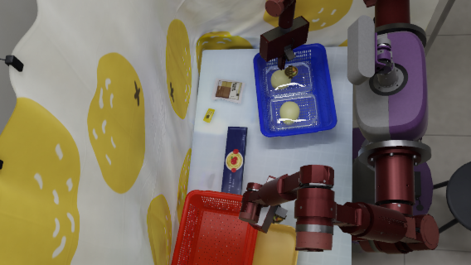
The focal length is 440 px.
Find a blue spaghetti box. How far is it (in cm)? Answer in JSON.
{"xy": [234, 169], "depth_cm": 162.6}
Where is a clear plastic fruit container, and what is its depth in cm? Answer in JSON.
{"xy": [272, 78], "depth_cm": 165.3}
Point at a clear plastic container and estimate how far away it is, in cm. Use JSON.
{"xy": [303, 113], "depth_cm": 159.1}
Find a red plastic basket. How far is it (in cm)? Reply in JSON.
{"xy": [249, 239], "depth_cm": 154.0}
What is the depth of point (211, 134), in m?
1.721
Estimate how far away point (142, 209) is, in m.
1.187
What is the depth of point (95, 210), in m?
0.924
